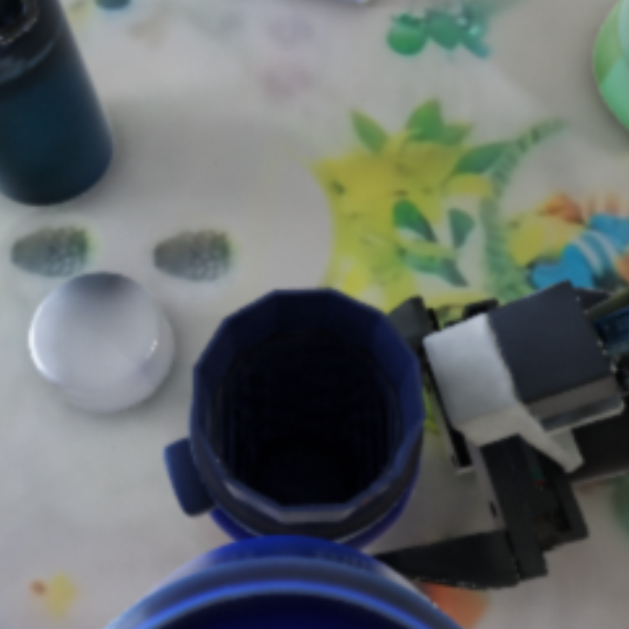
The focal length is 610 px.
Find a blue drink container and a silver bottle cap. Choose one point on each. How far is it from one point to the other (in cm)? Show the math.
Blue drink container: pixel (332, 398), depth ≈ 23.3 cm
Silver bottle cap: pixel (110, 335), depth ≈ 31.3 cm
Gap across the image ≈ 11.0 cm
Depth gap = 31.3 − 23.3 = 8.0 cm
Distance = √(gap across the image² + depth gap²) = √(11.0² + 8.0²) = 13.6 cm
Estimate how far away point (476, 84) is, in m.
0.42
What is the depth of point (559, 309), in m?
0.17
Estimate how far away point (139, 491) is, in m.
0.32
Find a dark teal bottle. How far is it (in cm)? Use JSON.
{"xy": [19, 95], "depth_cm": 30.5}
